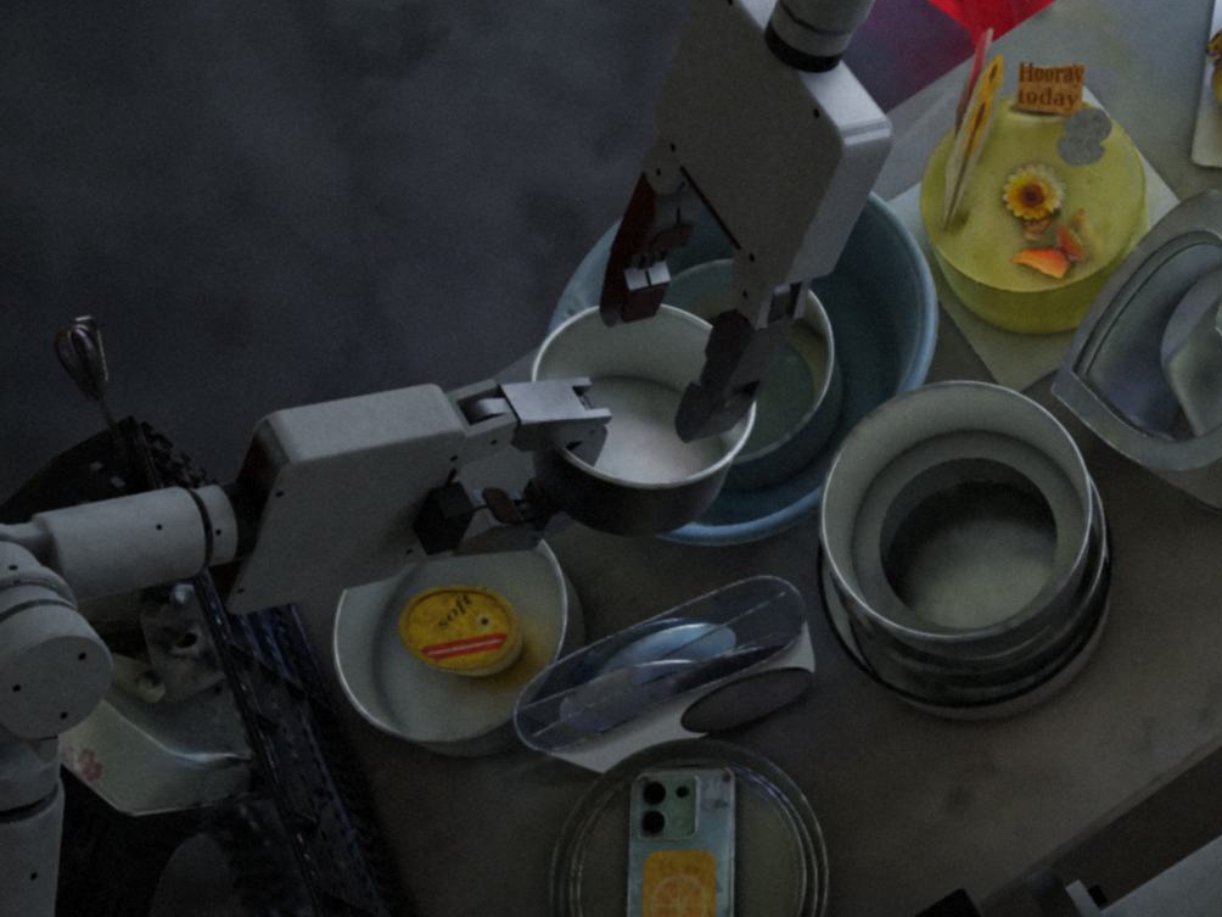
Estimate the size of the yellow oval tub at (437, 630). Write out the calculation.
Actual size ≈ 10.1 cm
Edge pixels: (398, 630), (519, 630)
Apparent size = 519 - 398 = 121 px
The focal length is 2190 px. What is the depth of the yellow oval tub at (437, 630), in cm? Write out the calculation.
Depth = focal length · actual size / apparent size = 2190 · 10.1 / 121 = 182.8 cm
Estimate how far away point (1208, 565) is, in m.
1.67
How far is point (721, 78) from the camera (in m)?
1.29
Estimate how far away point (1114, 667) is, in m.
1.65
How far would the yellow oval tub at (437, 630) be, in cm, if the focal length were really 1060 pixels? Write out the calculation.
Depth = focal length · actual size / apparent size = 1060 · 10.1 / 121 = 88.5 cm
